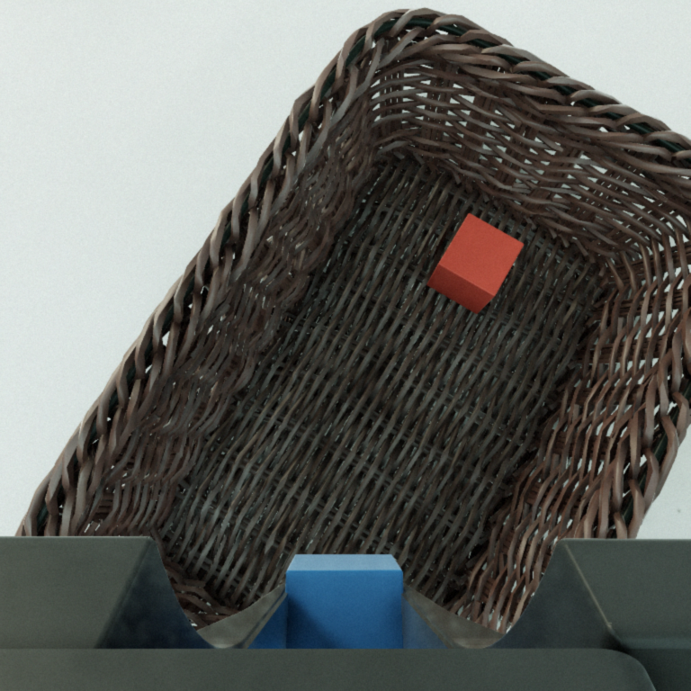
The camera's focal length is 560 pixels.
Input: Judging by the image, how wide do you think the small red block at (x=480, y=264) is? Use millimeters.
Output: 28
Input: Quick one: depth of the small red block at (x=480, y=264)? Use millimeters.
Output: 245
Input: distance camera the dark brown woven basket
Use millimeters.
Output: 275
